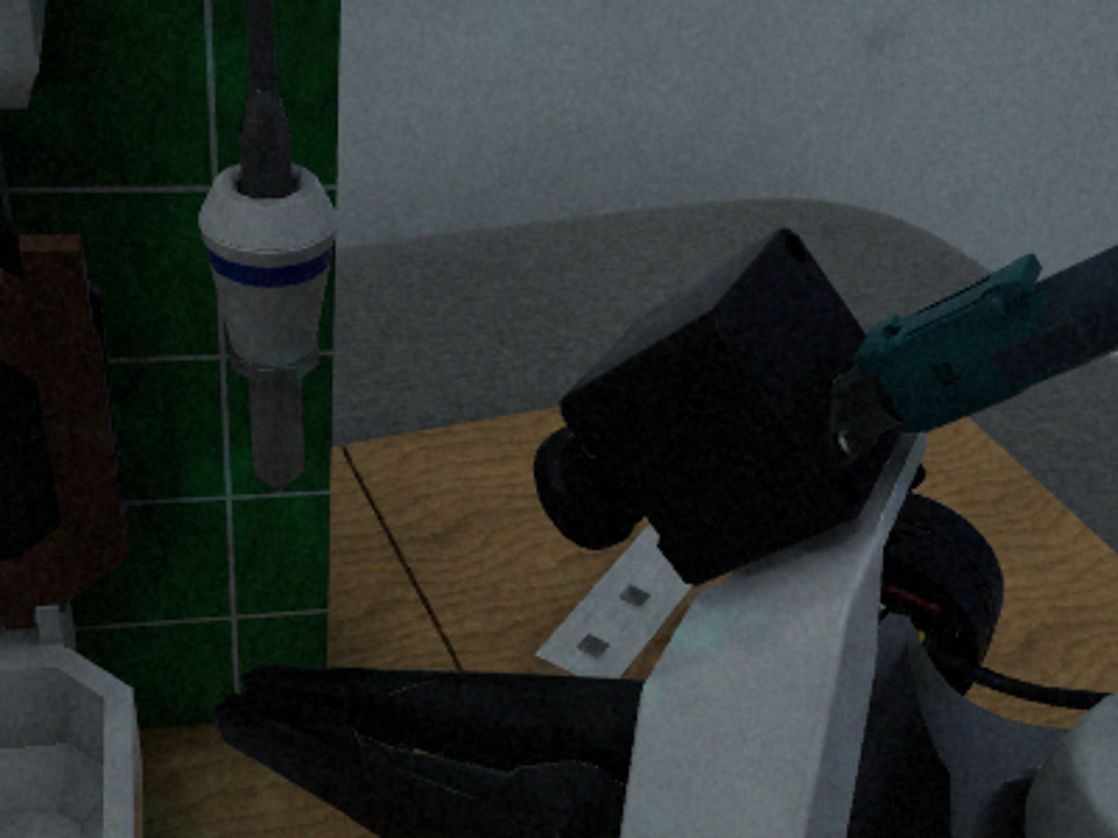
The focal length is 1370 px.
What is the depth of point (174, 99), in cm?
25.2
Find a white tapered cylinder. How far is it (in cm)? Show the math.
Position in the image: (278, 303)
Endpoints: (212, 276), (332, 246)
Span in pixels = √((332 - 212)² + (276 - 246)²) = 124 px
Physical span ≈ 2.0 cm
Depth = focal length × physical span / span in pixels = 1370 × 2.0 / 124 = 22.1 cm
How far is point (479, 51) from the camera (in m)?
0.766
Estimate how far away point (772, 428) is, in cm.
15.3
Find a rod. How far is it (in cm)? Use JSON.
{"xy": [266, 171], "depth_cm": 20.9}
